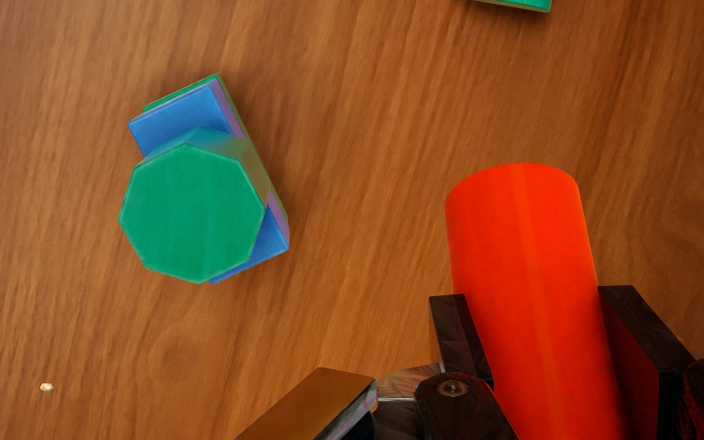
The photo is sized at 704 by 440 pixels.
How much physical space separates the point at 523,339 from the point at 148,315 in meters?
0.202

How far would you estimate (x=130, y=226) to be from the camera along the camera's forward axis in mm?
225

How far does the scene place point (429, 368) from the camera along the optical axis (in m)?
0.143

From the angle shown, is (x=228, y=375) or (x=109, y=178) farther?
(x=228, y=375)

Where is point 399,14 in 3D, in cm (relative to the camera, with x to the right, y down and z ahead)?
(1.7, -7.5, 30.0)

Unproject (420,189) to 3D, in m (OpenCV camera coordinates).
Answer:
(0.026, -0.012, 0.315)

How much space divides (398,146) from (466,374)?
0.624 ft

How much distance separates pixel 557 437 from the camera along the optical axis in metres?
0.141

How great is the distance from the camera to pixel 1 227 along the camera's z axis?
30.8 cm

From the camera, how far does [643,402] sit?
14.0 cm

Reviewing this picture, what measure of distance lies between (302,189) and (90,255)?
0.278 feet

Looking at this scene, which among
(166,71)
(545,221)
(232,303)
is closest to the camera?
(545,221)

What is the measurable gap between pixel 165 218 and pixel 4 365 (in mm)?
139

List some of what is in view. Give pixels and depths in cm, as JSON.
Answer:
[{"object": "green octagonal block", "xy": [216, 194], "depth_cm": 22.5}]

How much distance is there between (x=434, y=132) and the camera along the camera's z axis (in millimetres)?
311

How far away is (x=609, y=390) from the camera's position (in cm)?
14.9

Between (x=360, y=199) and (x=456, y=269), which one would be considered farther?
(x=360, y=199)

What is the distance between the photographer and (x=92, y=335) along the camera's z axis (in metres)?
0.320
